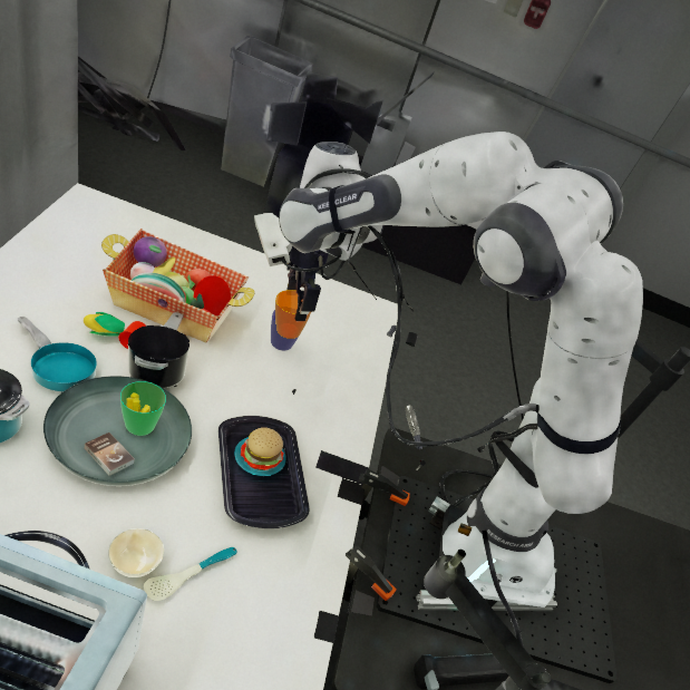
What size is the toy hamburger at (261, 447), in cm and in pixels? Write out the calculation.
Actual size: about 7.9 cm
Edges: (261, 428), (261, 470)
Size in the image = 470 - 428 = 42 px
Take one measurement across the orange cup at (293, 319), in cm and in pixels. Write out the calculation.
Actual size: about 10.1 cm
Edges: (293, 289), (293, 338)
Size in the image = 338 - 289 = 49 px
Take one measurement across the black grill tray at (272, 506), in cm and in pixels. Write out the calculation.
Actual size: about 15.3 cm
Edges: (221, 475), (301, 468)
Size in the image = sqrt((301 - 221)^2 + (475 - 468)^2) = 80 px
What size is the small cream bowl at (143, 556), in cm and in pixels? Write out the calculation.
Actual size: about 8.2 cm
Edges: (108, 552), (163, 552)
Size in the image = 163 - 108 = 55 px
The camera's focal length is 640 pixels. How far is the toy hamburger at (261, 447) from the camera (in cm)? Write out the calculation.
Distance = focal length * actual size / size in the image = 640 * 7.9 / 42 = 120.4 cm
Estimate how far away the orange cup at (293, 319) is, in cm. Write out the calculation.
Distance = focal length * actual size / size in the image = 640 * 10.1 / 49 = 131.9 cm
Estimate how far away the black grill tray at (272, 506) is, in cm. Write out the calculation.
Distance = focal length * actual size / size in the image = 640 * 15.3 / 80 = 122.4 cm
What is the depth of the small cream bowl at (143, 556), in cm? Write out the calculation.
Distance = focal length * actual size / size in the image = 640 * 8.2 / 55 = 95.4 cm
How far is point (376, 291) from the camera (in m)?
3.21
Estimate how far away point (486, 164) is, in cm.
78.3
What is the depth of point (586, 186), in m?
0.78
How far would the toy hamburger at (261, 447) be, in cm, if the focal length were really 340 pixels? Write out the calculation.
Distance = focal length * actual size / size in the image = 340 * 7.9 / 42 = 64.0 cm
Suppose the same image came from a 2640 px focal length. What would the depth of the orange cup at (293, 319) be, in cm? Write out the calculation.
Distance = focal length * actual size / size in the image = 2640 * 10.1 / 49 = 544.2 cm
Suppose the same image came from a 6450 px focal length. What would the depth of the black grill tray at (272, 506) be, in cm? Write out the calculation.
Distance = focal length * actual size / size in the image = 6450 * 15.3 / 80 = 1233.6 cm
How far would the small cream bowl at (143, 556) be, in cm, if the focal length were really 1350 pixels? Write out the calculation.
Distance = focal length * actual size / size in the image = 1350 * 8.2 / 55 = 201.3 cm
